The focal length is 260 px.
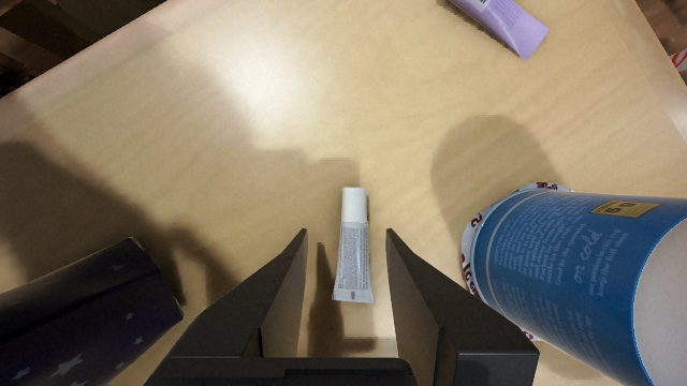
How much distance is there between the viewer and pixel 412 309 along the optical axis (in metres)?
0.094

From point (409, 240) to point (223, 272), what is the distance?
0.115m

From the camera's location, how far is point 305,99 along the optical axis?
6.38 inches

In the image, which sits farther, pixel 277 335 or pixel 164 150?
pixel 164 150

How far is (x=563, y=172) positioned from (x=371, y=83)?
134mm

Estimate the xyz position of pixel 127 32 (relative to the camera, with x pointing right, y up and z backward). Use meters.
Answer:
(-0.129, 0.096, -0.158)

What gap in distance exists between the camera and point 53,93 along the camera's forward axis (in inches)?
6.14

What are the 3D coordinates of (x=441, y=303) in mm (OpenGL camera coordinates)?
(30, -34, -80)

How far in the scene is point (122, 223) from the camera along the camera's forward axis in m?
0.157

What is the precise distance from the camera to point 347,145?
0.534 ft

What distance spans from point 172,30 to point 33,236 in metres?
0.146

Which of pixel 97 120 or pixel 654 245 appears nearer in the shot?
pixel 654 245

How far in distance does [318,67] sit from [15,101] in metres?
0.179

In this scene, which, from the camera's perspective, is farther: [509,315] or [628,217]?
[509,315]

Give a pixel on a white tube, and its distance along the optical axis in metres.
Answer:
(353, 278), 0.151 metres

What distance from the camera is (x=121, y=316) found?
4.54 inches

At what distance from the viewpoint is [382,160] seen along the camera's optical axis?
164mm

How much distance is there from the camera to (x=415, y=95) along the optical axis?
0.541ft
